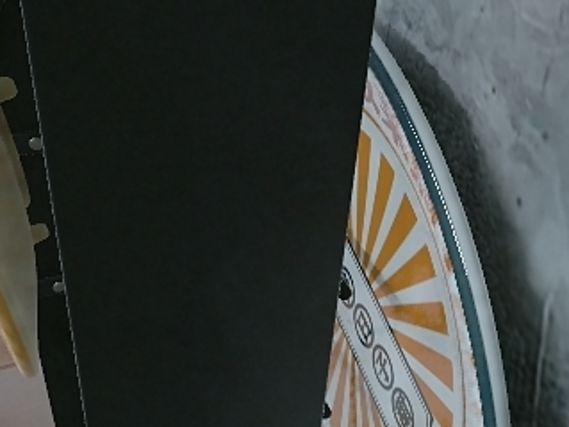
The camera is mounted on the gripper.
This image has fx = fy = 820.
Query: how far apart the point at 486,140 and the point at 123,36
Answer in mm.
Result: 69
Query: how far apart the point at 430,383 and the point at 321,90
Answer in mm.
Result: 75
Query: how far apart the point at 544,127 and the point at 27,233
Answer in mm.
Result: 144
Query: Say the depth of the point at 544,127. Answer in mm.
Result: 135
